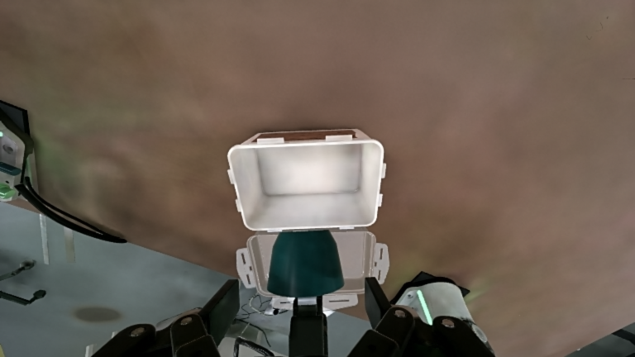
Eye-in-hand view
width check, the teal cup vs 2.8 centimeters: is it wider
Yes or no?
Yes.
